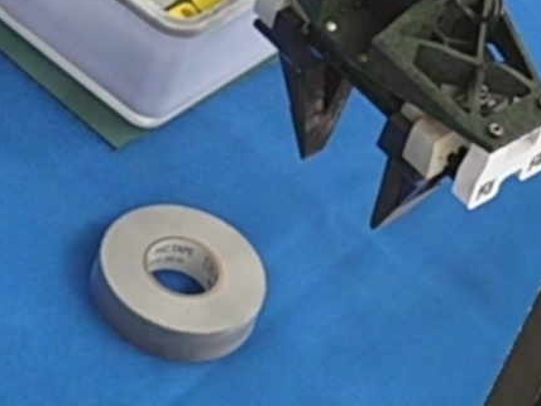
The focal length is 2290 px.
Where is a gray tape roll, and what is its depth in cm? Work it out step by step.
Location: (143, 249)
Edges: (97, 256), (258, 310)
Span in pixels = sqrt((258 - 97)^2 + (310 - 256)^2) = 170 px
Actual span: about 7.4 cm
Distance = focal length * actual span / span in pixels = 2290 * 7.4 / 170 = 99.7 cm
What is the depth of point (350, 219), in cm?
108.0
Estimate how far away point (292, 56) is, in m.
0.973
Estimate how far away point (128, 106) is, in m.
1.080
